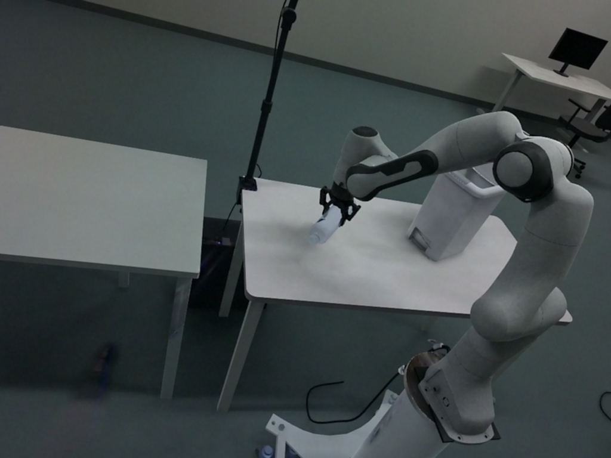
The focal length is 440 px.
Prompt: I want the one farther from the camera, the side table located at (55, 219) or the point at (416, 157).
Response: the side table located at (55, 219)

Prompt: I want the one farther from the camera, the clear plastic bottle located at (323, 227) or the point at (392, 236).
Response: the point at (392, 236)

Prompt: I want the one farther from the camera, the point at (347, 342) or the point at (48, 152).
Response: the point at (347, 342)

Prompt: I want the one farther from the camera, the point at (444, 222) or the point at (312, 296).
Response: the point at (444, 222)

